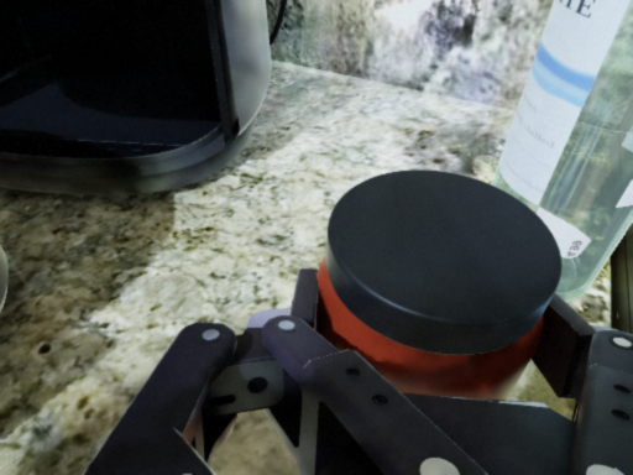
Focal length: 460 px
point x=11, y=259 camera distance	0.298 m
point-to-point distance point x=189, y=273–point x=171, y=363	0.197 m
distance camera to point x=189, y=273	0.291 m
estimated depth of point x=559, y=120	0.209 m
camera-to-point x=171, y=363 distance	0.100 m
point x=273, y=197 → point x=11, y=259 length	0.177 m
